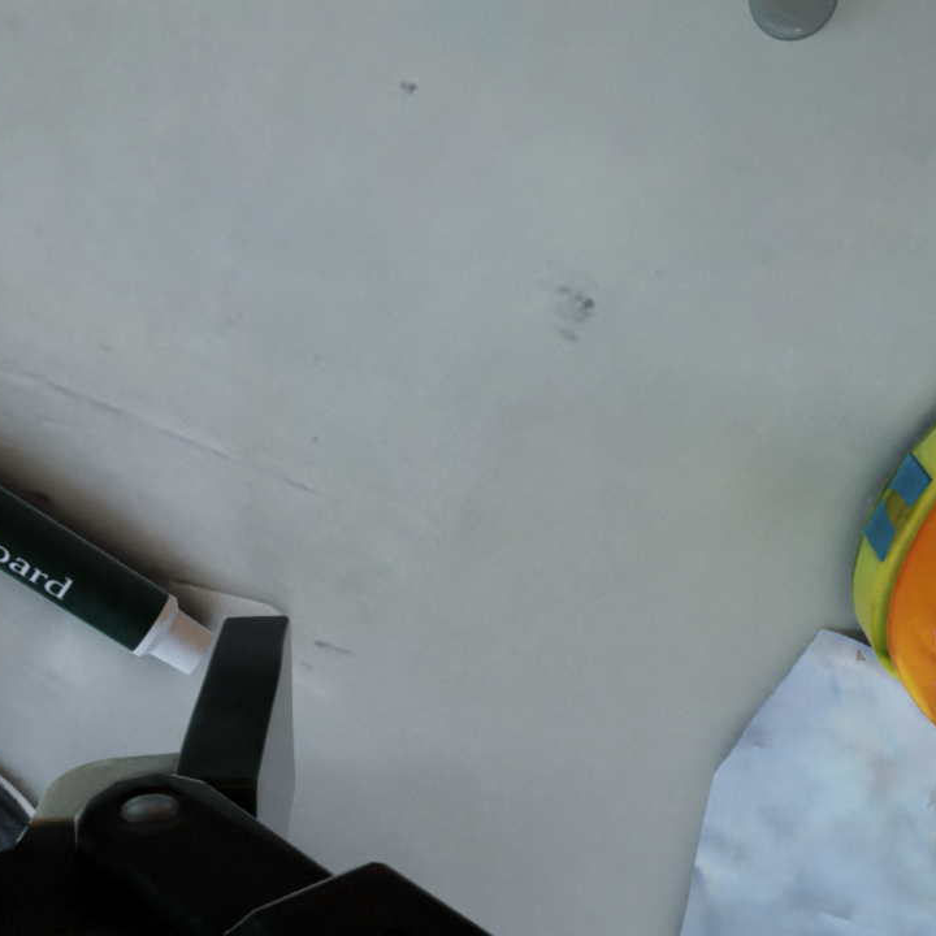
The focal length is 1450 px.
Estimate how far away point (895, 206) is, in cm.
32.7
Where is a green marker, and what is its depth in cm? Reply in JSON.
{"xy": [59, 572], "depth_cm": 34.8}
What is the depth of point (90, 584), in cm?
35.0
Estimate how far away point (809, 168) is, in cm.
32.5
